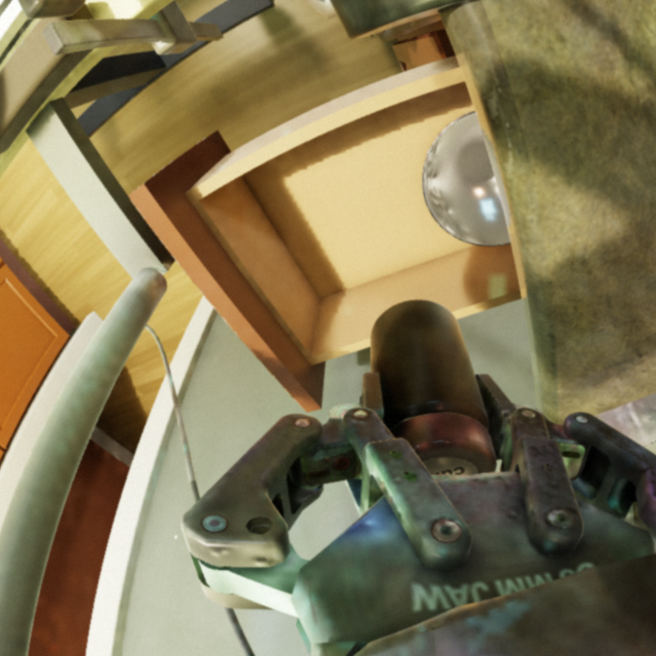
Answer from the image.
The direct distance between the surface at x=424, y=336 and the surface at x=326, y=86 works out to 96.0 cm.
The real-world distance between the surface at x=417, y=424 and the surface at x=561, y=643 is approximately 10.1 cm.
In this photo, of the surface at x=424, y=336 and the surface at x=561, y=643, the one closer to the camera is the surface at x=561, y=643.
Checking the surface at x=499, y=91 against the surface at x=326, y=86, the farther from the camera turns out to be the surface at x=326, y=86.
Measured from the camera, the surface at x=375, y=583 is 5.8 cm away.
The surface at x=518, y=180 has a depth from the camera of 14.5 cm.
